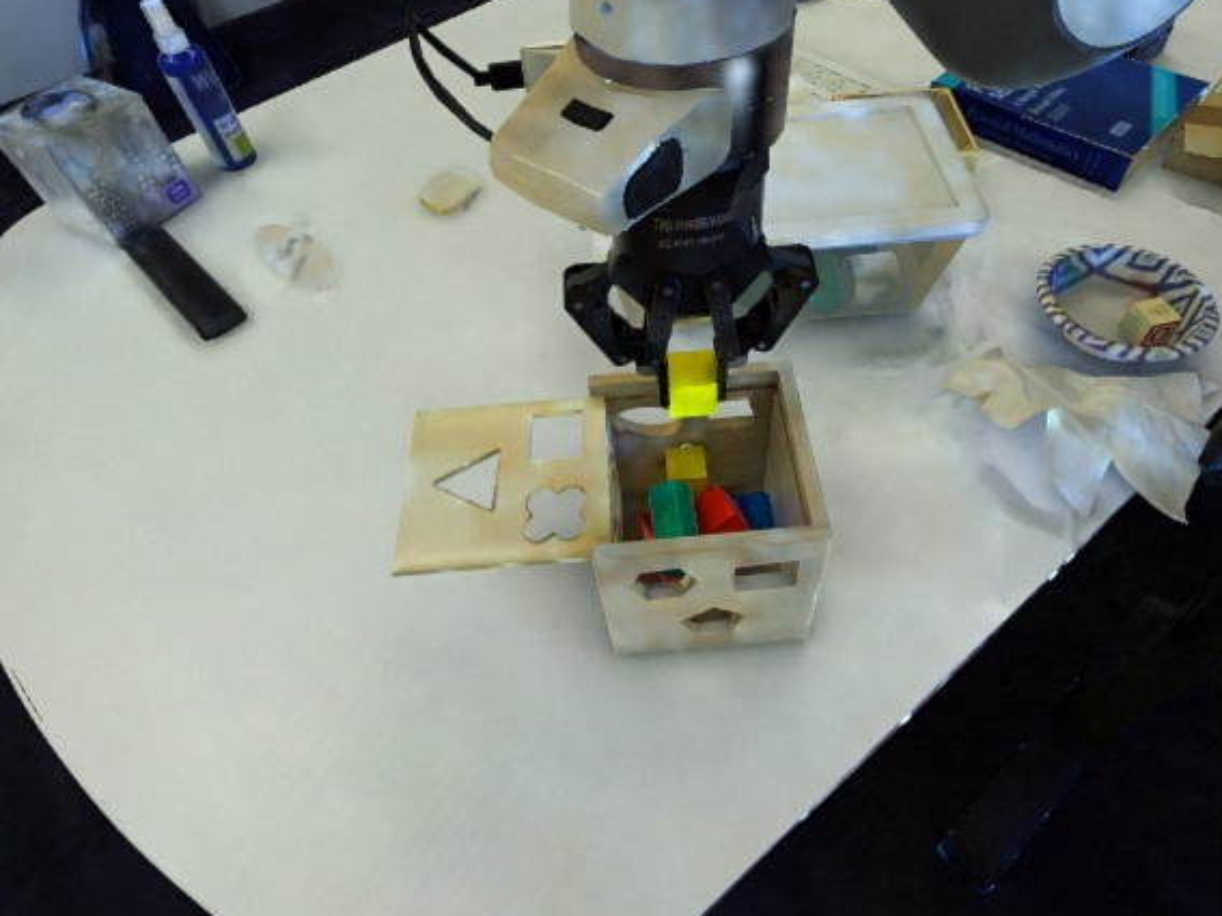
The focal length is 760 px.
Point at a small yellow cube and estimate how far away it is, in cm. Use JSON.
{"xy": [688, 367], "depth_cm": 46.8}
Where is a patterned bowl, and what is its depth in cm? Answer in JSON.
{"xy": [1078, 276], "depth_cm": 73.1}
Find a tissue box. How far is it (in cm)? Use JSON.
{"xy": [85, 151], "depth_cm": 78.8}
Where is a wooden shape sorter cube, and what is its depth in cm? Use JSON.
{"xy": [781, 589], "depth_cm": 47.7}
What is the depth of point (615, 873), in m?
0.462
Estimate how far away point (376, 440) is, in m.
0.676
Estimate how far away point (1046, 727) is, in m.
1.129
